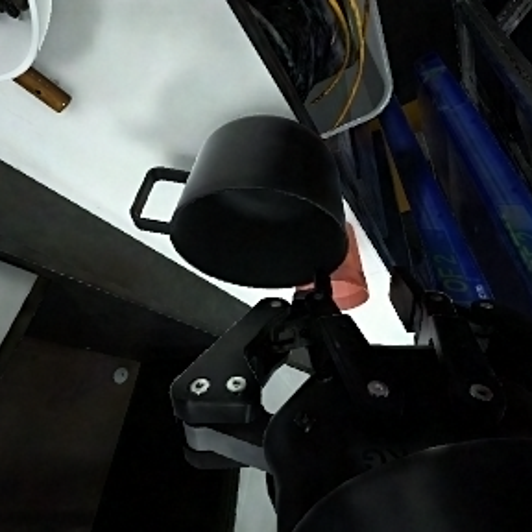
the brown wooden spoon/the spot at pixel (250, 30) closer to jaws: the spot at pixel (250, 30)
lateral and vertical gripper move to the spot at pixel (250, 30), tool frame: left 6 cm / up 14 cm
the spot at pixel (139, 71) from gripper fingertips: 20 cm
